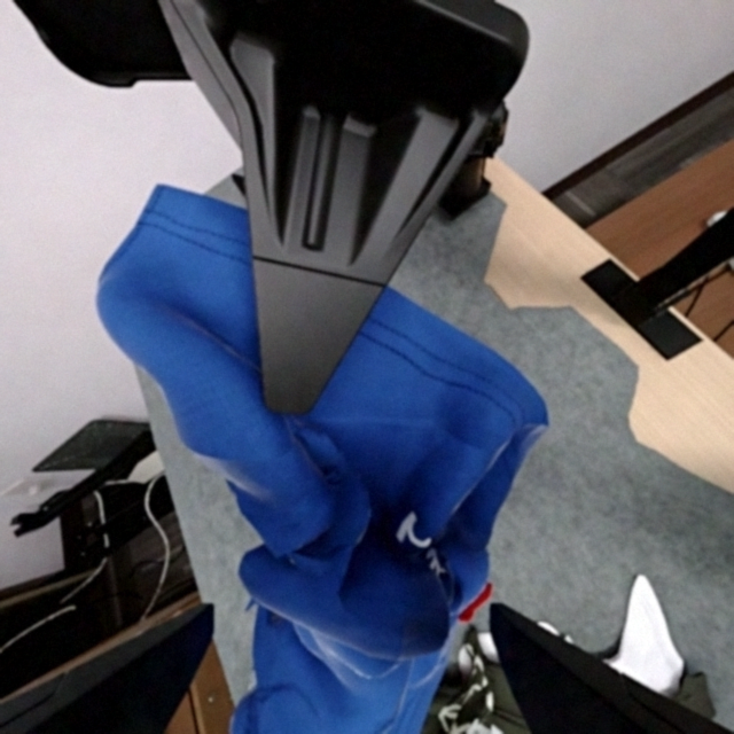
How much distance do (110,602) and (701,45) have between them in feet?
9.350

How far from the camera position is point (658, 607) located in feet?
0.831

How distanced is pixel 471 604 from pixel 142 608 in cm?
156.4

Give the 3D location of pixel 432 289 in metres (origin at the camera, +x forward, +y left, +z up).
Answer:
(0.387, -0.087, 0.102)

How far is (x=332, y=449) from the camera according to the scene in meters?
0.093

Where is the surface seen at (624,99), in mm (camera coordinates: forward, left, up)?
(913, -802, 834)

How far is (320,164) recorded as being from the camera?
6.0 cm

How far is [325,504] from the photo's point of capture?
0.292ft

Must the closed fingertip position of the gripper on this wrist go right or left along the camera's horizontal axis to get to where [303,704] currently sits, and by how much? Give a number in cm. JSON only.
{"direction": "left", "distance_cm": 2.5}

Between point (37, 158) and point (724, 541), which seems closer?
point (724, 541)

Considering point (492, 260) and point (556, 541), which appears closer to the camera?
point (556, 541)

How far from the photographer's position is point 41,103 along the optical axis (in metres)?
0.394

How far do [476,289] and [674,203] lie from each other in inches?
33.17

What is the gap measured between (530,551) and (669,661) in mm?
119

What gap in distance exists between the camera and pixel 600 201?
3.732ft

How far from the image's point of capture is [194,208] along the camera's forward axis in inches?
3.62

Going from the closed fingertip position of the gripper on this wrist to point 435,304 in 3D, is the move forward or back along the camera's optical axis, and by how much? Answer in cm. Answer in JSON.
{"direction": "forward", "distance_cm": 28.9}

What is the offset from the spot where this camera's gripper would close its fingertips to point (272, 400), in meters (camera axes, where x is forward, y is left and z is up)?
(-0.022, 0.018, 0.069)

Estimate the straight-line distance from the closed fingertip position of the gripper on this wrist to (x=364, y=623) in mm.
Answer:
19

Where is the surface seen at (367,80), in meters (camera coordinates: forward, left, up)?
(0.052, 0.000, 0.050)

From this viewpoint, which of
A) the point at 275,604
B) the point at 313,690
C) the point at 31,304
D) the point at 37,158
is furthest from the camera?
the point at 31,304

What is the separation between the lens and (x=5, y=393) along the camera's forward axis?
734 mm

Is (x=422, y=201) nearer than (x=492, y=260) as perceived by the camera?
Yes

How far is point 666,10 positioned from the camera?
0.725 meters

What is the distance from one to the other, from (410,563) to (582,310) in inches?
14.05

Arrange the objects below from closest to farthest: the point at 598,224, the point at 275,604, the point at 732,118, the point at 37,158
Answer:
the point at 275,604 → the point at 37,158 → the point at 598,224 → the point at 732,118

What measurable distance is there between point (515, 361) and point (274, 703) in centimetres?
33.7
